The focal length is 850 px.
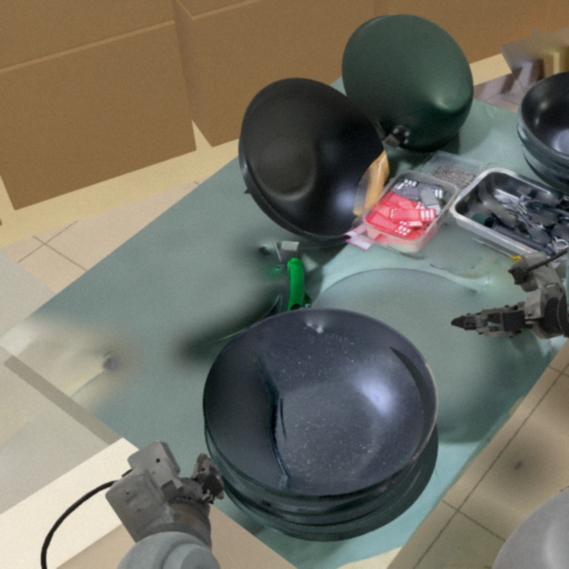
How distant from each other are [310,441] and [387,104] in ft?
2.641

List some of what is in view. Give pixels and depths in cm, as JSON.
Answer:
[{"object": "black wok", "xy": [285, 144], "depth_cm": 173.7}, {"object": "green pan", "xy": [411, 82], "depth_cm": 174.1}]

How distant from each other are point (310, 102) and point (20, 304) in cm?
71.2

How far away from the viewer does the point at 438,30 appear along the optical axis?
1815 mm

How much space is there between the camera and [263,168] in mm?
1692

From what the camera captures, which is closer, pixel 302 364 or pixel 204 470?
pixel 204 470

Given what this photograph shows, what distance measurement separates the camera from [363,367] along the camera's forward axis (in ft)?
4.216

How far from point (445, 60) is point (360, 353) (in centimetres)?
79.8

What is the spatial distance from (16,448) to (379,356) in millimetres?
640

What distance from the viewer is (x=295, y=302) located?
1.511m

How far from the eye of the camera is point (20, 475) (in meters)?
1.397

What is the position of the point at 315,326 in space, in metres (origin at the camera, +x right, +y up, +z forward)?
(0.047, -0.065, 1.302)

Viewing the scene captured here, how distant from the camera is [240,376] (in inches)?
49.65

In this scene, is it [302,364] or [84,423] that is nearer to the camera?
[302,364]

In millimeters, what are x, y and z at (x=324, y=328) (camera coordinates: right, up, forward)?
(62, -68, 1301)

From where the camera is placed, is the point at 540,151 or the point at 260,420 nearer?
the point at 260,420

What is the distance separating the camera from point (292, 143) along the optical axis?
1746 millimetres

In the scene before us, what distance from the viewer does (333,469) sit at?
3.898ft
